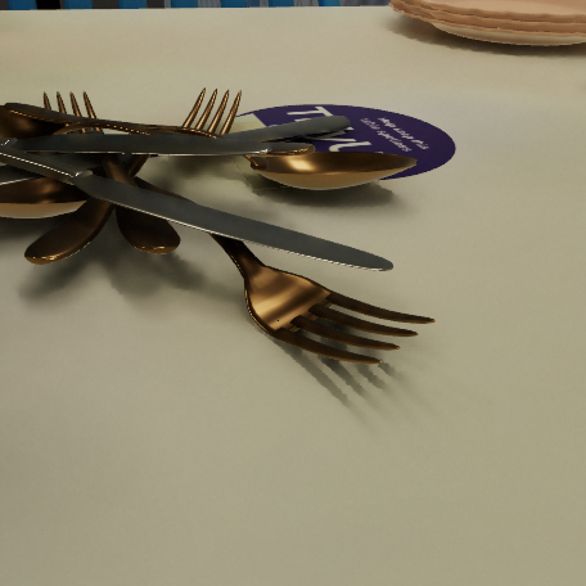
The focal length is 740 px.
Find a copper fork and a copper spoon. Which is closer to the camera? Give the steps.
Copper fork: at (269, 289), depth: about 23.0 cm
Copper spoon: at (342, 171), depth: about 32.5 cm
Depths: 23.0 < 32.5
Closer: copper fork
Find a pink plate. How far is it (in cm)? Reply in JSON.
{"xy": [500, 35], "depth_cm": 59.6}
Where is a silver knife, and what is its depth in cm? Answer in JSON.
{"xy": [75, 177], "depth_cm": 25.3}
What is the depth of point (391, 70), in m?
0.519
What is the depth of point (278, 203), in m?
0.305
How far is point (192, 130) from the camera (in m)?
0.328
